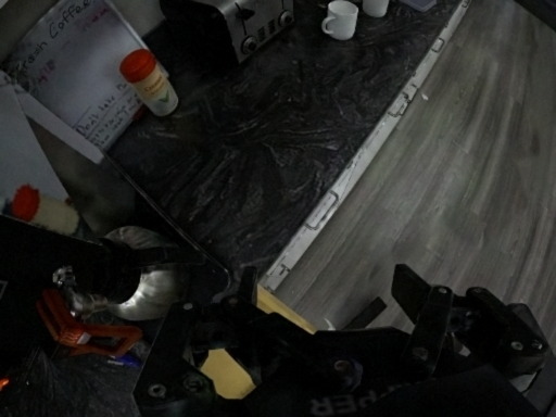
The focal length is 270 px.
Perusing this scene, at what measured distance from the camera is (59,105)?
1.416ft

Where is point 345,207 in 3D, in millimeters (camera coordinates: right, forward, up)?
(354, 1391, 3)

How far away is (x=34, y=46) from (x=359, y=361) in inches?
27.15

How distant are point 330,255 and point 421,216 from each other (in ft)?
1.82

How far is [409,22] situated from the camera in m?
0.63

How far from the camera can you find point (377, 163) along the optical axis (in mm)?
1442

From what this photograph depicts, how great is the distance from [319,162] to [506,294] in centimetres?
155.3

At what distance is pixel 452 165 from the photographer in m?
1.40

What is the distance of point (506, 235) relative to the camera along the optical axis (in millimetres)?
1255

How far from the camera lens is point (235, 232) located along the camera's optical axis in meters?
0.50

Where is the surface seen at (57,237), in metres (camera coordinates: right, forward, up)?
(-0.126, 0.119, -0.016)

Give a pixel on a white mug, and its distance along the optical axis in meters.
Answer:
[338,25], 0.570 meters

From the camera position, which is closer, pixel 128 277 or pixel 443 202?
pixel 128 277

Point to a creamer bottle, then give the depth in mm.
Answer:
[161,101], 539 mm

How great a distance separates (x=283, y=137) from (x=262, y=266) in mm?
263

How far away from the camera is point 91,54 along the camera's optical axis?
435mm

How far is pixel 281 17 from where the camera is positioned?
58.0 cm

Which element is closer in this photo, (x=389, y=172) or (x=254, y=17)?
(x=254, y=17)

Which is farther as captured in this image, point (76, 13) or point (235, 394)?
point (235, 394)

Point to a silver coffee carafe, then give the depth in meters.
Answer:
(138, 293), 0.357 meters
